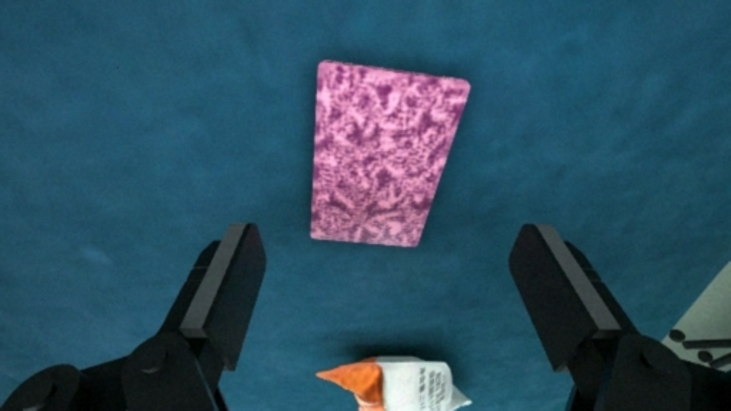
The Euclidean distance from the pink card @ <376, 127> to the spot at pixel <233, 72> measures six centimetres.
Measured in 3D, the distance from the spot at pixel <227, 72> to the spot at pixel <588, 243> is twenty centimetres.
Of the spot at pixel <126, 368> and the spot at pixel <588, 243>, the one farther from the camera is the spot at pixel <588, 243>.
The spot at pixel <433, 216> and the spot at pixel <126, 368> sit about thirteen centimetres from each other.
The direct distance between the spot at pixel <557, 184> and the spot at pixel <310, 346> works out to twenty centimetres.
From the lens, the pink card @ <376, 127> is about thirteen centimetres away.
